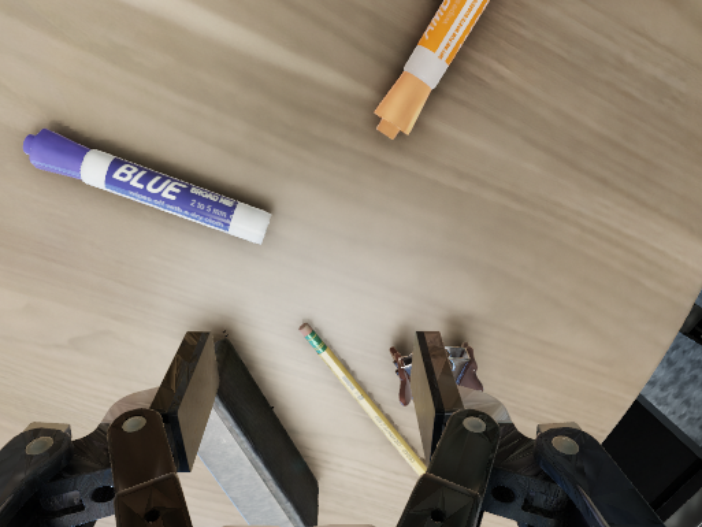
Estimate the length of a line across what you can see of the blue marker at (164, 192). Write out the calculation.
True size: about 9.2 cm
Endpoints: (82, 163), (266, 229)
Apparent size = sqrt((266 - 82)^2 + (229 - 163)^2) = 195 px
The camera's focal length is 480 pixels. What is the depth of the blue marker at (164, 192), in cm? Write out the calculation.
Distance from the camera = focal length * true size / apparent size = 480 * 9.2 / 195 = 22.6 cm
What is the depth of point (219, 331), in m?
0.28
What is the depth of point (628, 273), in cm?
27.9
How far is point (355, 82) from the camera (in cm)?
23.5
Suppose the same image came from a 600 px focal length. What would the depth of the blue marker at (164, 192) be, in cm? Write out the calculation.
Distance from the camera = focal length * true size / apparent size = 600 * 9.2 / 195 = 28.3 cm
